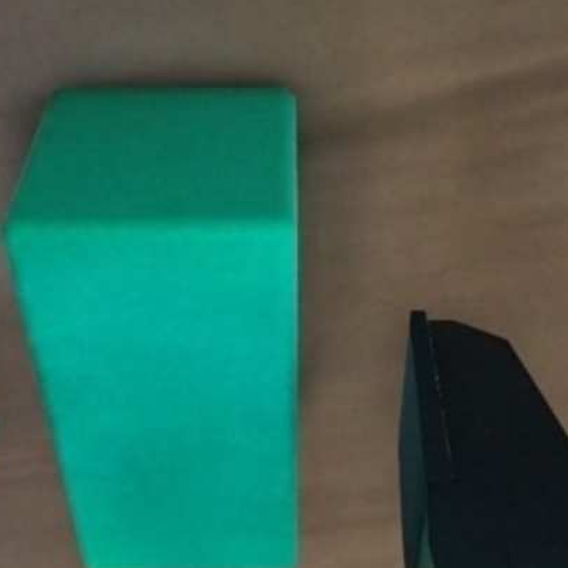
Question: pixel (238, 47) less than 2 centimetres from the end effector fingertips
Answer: No.

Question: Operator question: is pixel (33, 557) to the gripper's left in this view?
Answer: Yes.

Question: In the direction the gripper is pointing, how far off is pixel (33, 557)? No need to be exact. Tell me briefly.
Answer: Depth-wise, along the approach, pixel (33, 557) lies in front of the fingers by 1 inch.

